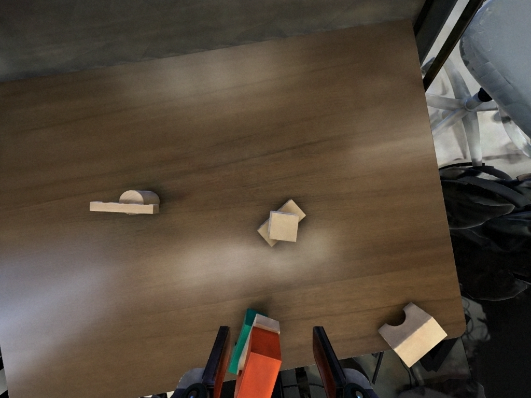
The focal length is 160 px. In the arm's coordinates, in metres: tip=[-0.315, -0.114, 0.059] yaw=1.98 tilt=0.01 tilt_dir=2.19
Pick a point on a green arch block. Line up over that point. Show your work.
Green arch block: pixel (237, 354)
Where the gripper would land: (268, 273)
Offset right in the image ≈ -0.037 m
Offset up in the image ≈ -0.081 m
Image right, in the arm's axes = (cos(yaw), sin(yaw)) = (cos(1.98), sin(1.98)) = (-0.398, 0.917)
Image up, in the arm's axes = (-sin(yaw), cos(yaw)) = (-0.917, -0.398)
Move = offset right * image right + offset up * image up = -0.037 * (-0.398, 0.917) + (-0.081) * (-0.917, -0.398) = (0.089, -0.002) m
Goal = tip + move = (-0.315, -0.114) + (0.089, -0.002) = (-0.226, -0.116) m
Length of the move = sqrt(0.089^2 + (-0.002)^2) = 0.089 m
Lined up before moving (within 0.02 m)? 0.089 >= 0.02, so no
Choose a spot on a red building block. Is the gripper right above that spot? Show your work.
Red building block: pixel (269, 360)
Where the gripper would land: (268, 273)
Offset right in the image ≈ -0.001 m
Offset up in the image ≈ -0.043 m
Image right, in the arm's axes = (cos(yaw), sin(yaw)) = (cos(1.98), sin(1.98)) = (-0.398, 0.917)
Image up, in the arm's axes = (-sin(yaw), cos(yaw)) = (-0.917, -0.398)
Move = offset right * image right + offset up * image up = -0.001 * (-0.398, 0.917) + (-0.043) * (-0.917, -0.398) = (0.040, 0.016) m
Goal = tip + move = (-0.315, -0.114) + (0.040, 0.016) = (-0.275, -0.098) m
Length of the move = sqrt(0.040^2 + 0.016^2) = 0.043 m
Lined up (within 0.02 m)? 0.043 >= 0.02, so no
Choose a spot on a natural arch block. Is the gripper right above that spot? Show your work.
Natural arch block: pixel (424, 326)
Where the gripper would land: (268, 273)
Offset right in the image ≈ 0.186 m
Offset up in the image ≈ -0.050 m
Image right, in the arm's axes = (cos(yaw), sin(yaw)) = (cos(1.98), sin(1.98)) = (-0.398, 0.917)
Image up, in the arm's axes = (-sin(yaw), cos(yaw)) = (-0.917, -0.398)
Move = offset right * image right + offset up * image up = 0.186 * (-0.398, 0.917) + (-0.050) * (-0.917, -0.398) = (-0.028, 0.190) m
Goal = tip + move = (-0.315, -0.114) + (-0.028, 0.190) = (-0.343, 0.076) m
Length of the move = sqrt((-0.028)^2 + 0.190^2) = 0.192 m
Lined up (within 0.02 m)? 0.192 >= 0.02, so no
